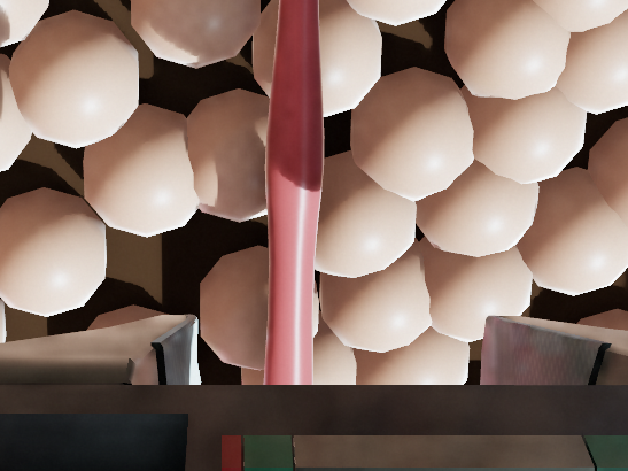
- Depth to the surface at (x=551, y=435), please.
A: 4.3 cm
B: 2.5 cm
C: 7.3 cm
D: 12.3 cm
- D
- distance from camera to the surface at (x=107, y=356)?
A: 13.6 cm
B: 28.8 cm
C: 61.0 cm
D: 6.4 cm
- A
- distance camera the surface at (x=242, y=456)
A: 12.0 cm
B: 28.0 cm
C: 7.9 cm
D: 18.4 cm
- A
